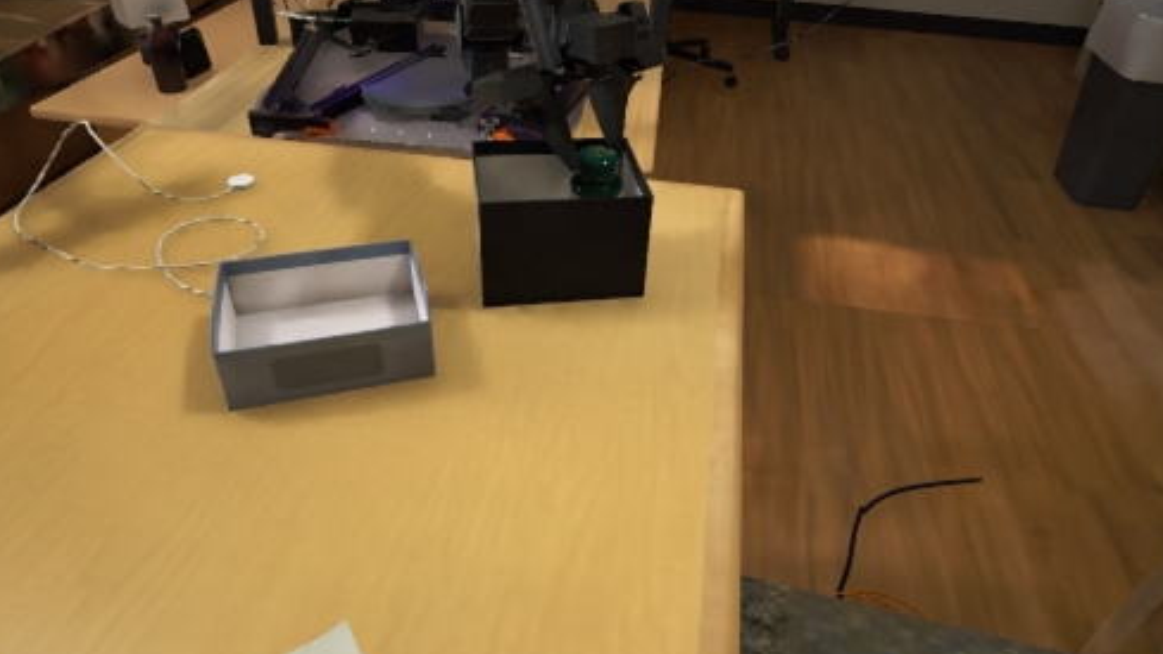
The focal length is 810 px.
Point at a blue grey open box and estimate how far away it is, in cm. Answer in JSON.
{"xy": [274, 298], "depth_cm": 70.3}
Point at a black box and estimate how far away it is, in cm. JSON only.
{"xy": [581, 260], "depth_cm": 72.1}
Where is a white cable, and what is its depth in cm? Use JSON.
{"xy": [234, 184], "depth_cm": 88.3}
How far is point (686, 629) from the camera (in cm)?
48.0
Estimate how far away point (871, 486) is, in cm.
160.6
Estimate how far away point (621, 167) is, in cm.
80.8
